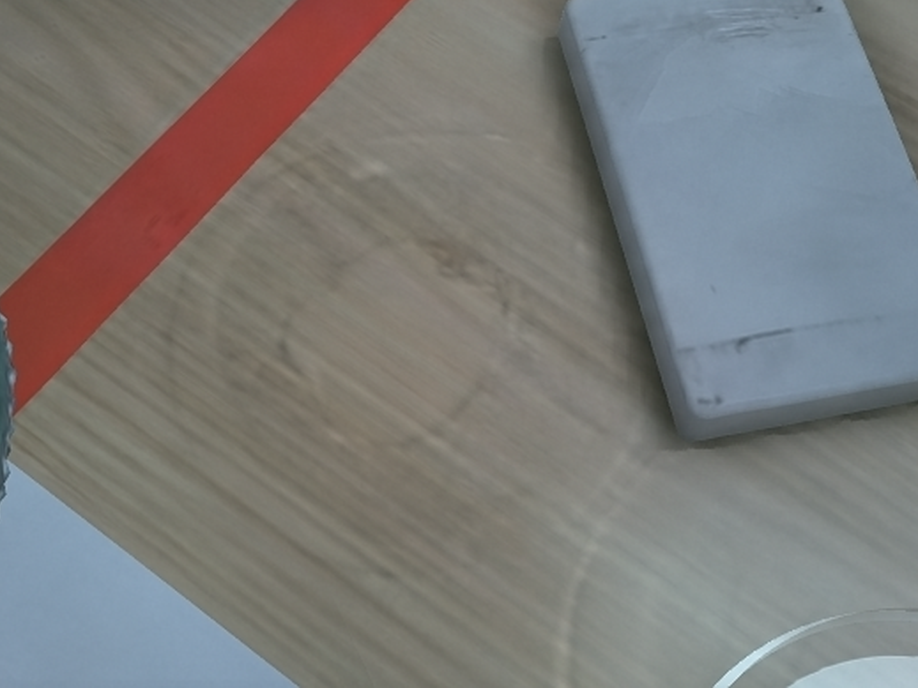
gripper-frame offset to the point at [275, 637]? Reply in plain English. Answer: 4.4 cm to the left, 11.6 cm down and 11.4 cm forward in the hand's frame.
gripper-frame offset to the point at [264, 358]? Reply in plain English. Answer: 4.9 cm to the left, 8.0 cm down and 15.6 cm forward in the hand's frame.
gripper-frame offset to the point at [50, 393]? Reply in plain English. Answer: 9.0 cm to the left, 8.4 cm down and 14.8 cm forward in the hand's frame.
